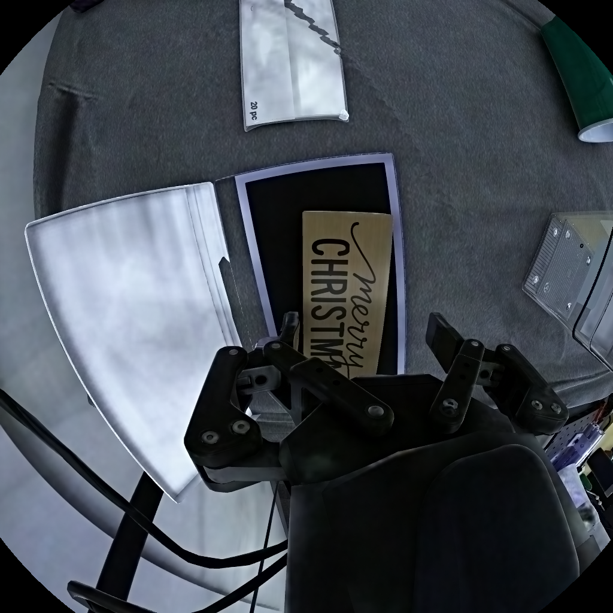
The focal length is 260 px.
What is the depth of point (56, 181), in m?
0.143
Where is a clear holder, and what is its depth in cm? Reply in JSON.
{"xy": [575, 253], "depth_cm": 12.0}
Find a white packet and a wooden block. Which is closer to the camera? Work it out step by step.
White packet: at (303, 31), depth ≈ 10.7 cm
Wooden block: at (337, 306), depth ≈ 15.9 cm
Comparison: 10.7 < 15.9
Answer: white packet
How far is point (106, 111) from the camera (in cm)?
13.0
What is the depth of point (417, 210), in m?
0.163
